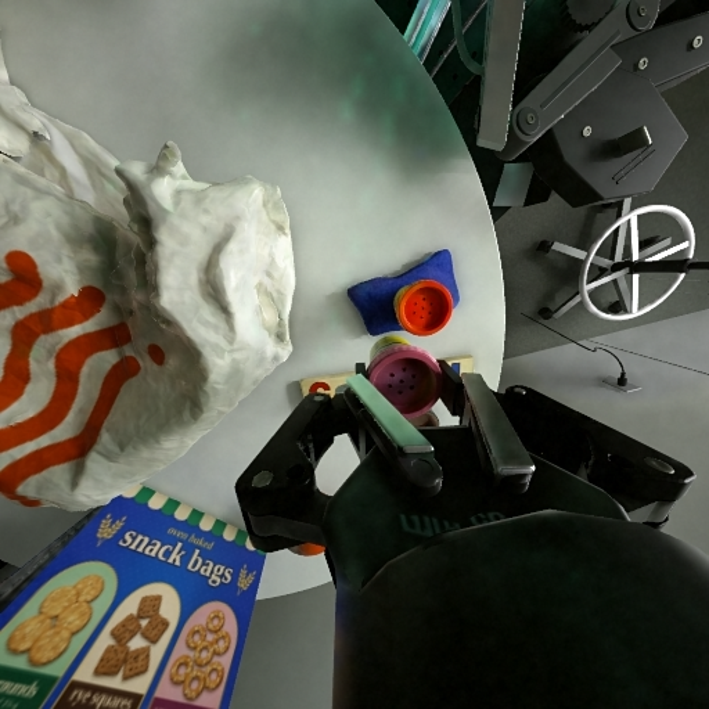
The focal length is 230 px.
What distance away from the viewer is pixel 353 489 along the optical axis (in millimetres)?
70

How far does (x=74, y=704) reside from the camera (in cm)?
20.5

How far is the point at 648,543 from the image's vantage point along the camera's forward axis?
0.107 ft

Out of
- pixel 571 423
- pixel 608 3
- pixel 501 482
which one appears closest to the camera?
pixel 501 482

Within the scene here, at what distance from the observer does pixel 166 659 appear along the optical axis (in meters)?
0.25

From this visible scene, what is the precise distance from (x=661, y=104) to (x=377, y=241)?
1.008 feet

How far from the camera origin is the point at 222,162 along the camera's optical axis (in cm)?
22.5

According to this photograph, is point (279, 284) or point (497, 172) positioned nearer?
point (279, 284)

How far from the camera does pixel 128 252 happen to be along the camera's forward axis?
8.08 inches

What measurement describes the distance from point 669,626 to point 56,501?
1.373ft

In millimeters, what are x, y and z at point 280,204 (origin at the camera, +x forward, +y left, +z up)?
(188, 60, 121)

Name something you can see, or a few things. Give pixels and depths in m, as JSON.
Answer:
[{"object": "stool", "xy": [625, 266], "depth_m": 1.088}]

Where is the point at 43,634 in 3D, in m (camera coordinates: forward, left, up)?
(0.222, 0.295, -0.266)

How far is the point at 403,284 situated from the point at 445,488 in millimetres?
218

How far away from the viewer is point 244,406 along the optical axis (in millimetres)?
313

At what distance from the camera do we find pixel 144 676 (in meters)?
0.23

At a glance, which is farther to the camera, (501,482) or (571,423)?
(571,423)

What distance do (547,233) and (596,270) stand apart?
378 mm
